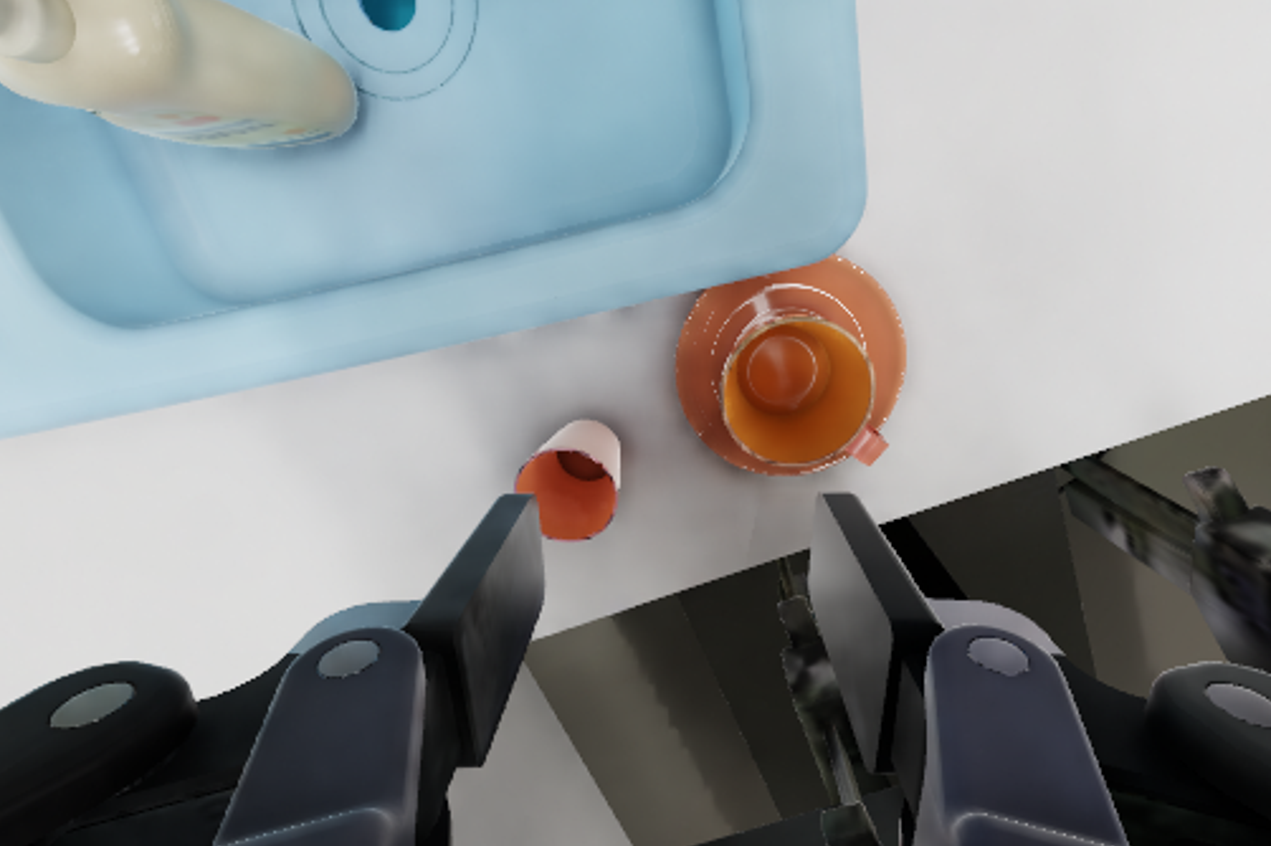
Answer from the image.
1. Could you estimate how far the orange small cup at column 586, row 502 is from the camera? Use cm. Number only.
26.3
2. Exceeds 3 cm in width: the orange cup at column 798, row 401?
Yes.
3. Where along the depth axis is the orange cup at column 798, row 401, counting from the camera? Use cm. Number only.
26.3
